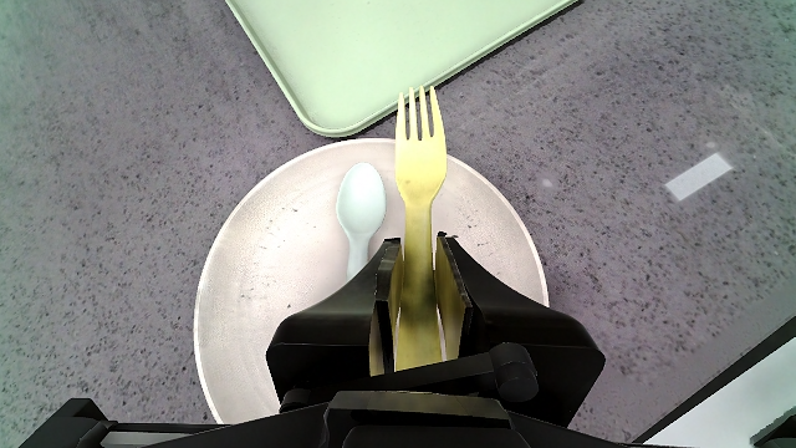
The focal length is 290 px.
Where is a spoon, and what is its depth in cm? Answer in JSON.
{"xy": [352, 198], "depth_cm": 19.4}
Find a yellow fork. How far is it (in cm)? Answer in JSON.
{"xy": [421, 317], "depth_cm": 11.9}
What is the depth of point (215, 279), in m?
0.172
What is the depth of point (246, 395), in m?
0.161
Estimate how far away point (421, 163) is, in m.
0.137
